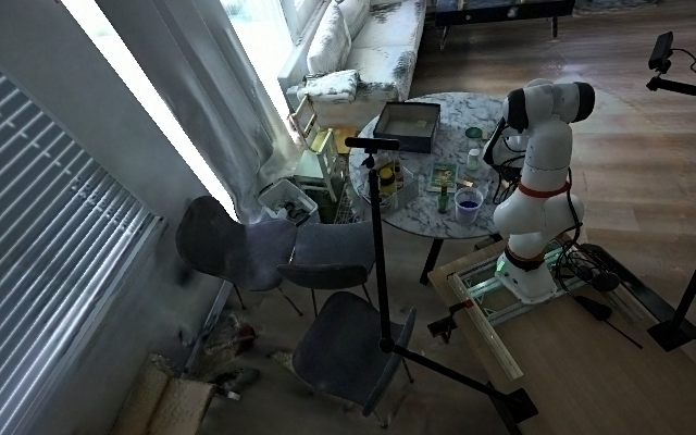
> Estimate the distance from the camera to the open box at 394,121.
a: 1.07 m b: 2.00 m c: 0.58 m
b: 2.00 m
> How far is the chair at 343,351 from me, looking through this camera?
a: 0.72 m b: 0.33 m c: 0.15 m d: 1.56 m
d: 1.56 m
> Tell which is farther away: the surface at 388,175 or the surface at 327,59.
a: the surface at 327,59 b: the surface at 388,175
a: the surface at 327,59
> Can you tell how far the clear storage bin at 413,193 is from the camera?
a: 1.61 m b: 0.53 m c: 2.79 m d: 0.93 m
a: 1.61 m
> For this image, determine the depth of the surface at 390,278.
a: 0.55 m b: 4.49 m c: 1.10 m d: 2.23 m
d: 2.23 m
> Which of the two, the surface at 309,103 or the surface at 695,278, is further from the camera?
a: the surface at 695,278 b: the surface at 309,103
b: the surface at 309,103
> The surface at 208,277 is how far from the camera?
a: 1.30 m b: 2.17 m
b: 2.17 m
> In this picture, how far from the camera is the surface at 545,398?
a: 0.66 m b: 1.10 m c: 0.24 m d: 0.40 m
b: 1.10 m
